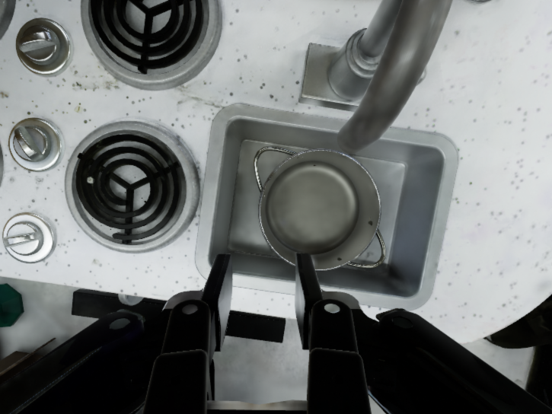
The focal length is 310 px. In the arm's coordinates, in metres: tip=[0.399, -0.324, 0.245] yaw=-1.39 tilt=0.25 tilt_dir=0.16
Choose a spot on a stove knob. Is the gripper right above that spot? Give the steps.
Stove knob: at (36, 39)
Where the gripper would land: (265, 224)
Error right in the image ≈ -0.210 m
Error up in the image ≈ 0.178 m
Image right, in the arm's axes = (cos(yaw), sin(yaw)) = (cos(-1.39), sin(-1.39)) = (0.180, -0.984)
Image up, in the arm's axes = (-sin(yaw), cos(yaw)) = (0.984, 0.180)
Move = error right × image right + error up × image up = -0.210 × (0.180, -0.984) + 0.178 × (0.984, 0.180) = (0.137, 0.239) m
Goal = tip + move = (0.399, -0.324) + (0.137, 0.239) = (0.536, -0.085) m
Length of the move = √(0.137² + 0.239²) = 0.275 m
Lined up (within 0.02 m)? 0.275 ≥ 0.02, so no
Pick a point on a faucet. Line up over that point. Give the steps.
Faucet: at (415, 35)
Where the gripper would land: (265, 224)
Error right in the image ≈ 0.061 m
Error up in the image ≈ 0.098 m
Image right, in the arm's axes = (cos(yaw), sin(yaw)) = (cos(-1.39), sin(-1.39)) = (0.180, -0.984)
Image up, in the arm's axes = (-sin(yaw), cos(yaw)) = (0.984, 0.180)
Move = error right × image right + error up × image up = 0.061 × (0.180, -0.984) + 0.098 × (0.984, 0.180) = (0.107, -0.042) m
Goal = tip + move = (0.399, -0.324) + (0.107, -0.042) = (0.506, -0.366) m
Length of the move = √(0.107² + (-0.042)²) = 0.115 m
Lined up to begin with (within 0.02 m)? 0.115 ≥ 0.02, so no
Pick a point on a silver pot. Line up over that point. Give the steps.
Silver pot: at (338, 208)
Where the gripper would land: (265, 224)
Error right in the image ≈ 0.090 m
Error up in the image ≈ 0.016 m
Image right, in the arm's axes = (cos(yaw), sin(yaw)) = (cos(-1.39), sin(-1.39)) = (0.180, -0.984)
Image up, in the arm's axes = (-sin(yaw), cos(yaw)) = (0.984, 0.180)
Move = error right × image right + error up × image up = 0.090 × (0.180, -0.984) + 0.016 × (0.984, 0.180) = (0.032, -0.086) m
Goal = tip + move = (0.399, -0.324) + (0.032, -0.086) = (0.431, -0.410) m
Length of the move = √(0.032² + (-0.086)²) = 0.092 m
Lined up to begin with (within 0.02 m)? 0.092 ≥ 0.02, so no
